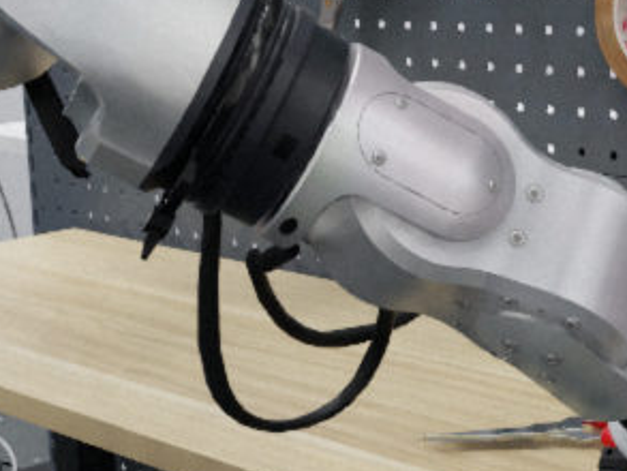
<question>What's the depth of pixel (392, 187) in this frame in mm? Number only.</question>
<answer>400</answer>
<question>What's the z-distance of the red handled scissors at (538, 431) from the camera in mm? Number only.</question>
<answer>753</answer>
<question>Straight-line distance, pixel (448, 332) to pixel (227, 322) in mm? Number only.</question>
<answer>151</answer>
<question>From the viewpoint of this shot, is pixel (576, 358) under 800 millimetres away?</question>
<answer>Yes.</answer>
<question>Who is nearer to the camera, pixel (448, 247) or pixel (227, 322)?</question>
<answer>pixel (448, 247)</answer>
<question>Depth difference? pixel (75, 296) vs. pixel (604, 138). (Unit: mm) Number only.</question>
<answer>191</answer>
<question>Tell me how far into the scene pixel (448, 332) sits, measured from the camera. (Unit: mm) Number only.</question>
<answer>970</answer>
